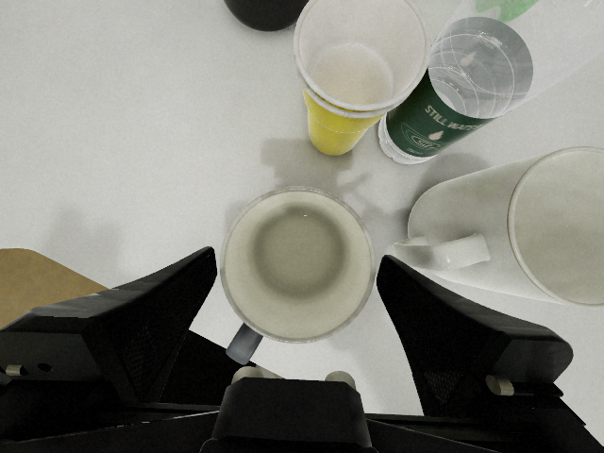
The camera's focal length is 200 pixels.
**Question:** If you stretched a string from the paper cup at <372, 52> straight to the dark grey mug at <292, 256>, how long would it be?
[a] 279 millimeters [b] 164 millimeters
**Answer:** [b] 164 millimeters

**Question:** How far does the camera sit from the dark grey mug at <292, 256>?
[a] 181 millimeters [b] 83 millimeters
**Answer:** [a] 181 millimeters

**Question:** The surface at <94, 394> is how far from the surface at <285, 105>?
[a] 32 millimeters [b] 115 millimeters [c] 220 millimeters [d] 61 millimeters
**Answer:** [c] 220 millimeters

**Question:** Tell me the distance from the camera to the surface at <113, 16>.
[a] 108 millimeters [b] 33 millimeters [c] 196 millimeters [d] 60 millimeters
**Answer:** [c] 196 millimeters

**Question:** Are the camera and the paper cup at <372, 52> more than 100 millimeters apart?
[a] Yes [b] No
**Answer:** [a] Yes

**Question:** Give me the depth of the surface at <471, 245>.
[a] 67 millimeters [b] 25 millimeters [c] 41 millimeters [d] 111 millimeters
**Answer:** [d] 111 millimeters

